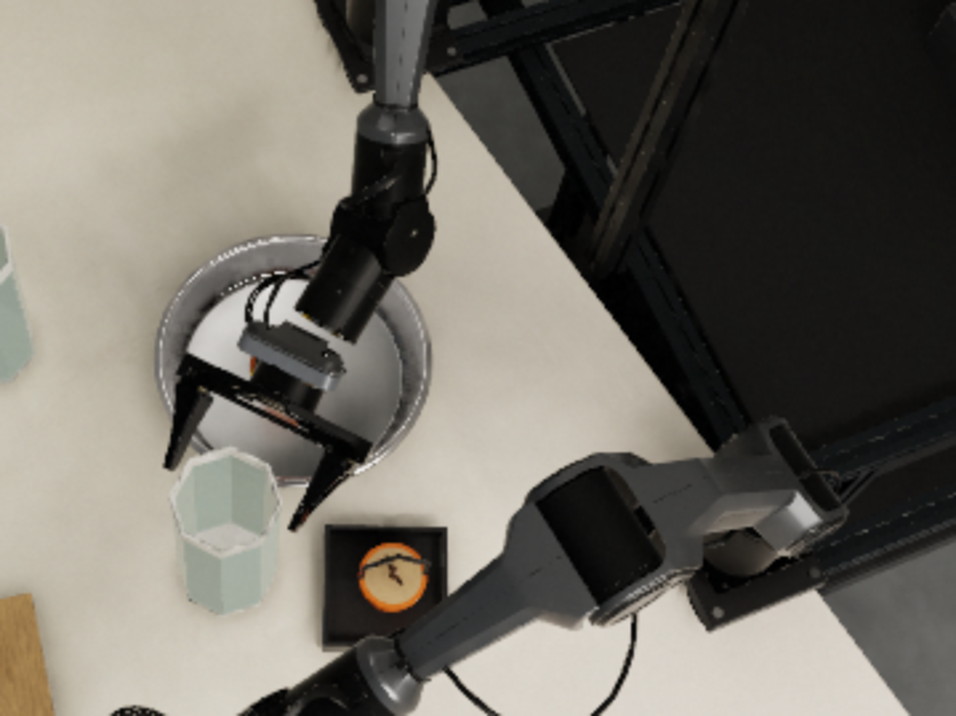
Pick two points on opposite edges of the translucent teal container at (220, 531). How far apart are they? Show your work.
Real size ≈ 7.7 cm
Edge pixels: (175, 538), (279, 524)
Size in the image = sqrt((279 - 175)^2 + (538 - 524)^2) = 105 px
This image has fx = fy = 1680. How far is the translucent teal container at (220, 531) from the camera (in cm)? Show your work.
Depth = focal length * real size / size in the image = 1680 * 7.7 / 105 = 123.2 cm
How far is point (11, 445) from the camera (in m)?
1.45
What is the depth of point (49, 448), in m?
1.45
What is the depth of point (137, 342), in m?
1.50
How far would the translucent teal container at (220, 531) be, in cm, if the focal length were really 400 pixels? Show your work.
Depth = focal length * real size / size in the image = 400 * 7.7 / 105 = 29.3 cm
